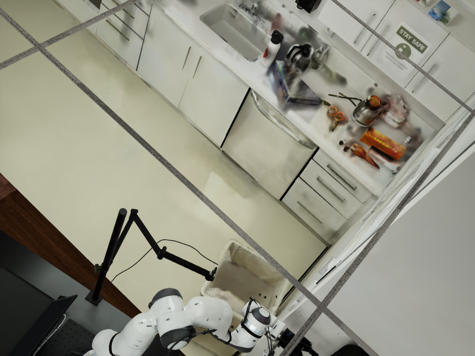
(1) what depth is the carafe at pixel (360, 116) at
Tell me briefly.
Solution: The range from the camera to the carafe at pixel (360, 116) is 3.74 m.
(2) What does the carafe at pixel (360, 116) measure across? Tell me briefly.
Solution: The carafe at pixel (360, 116) has a width of 0.22 m.
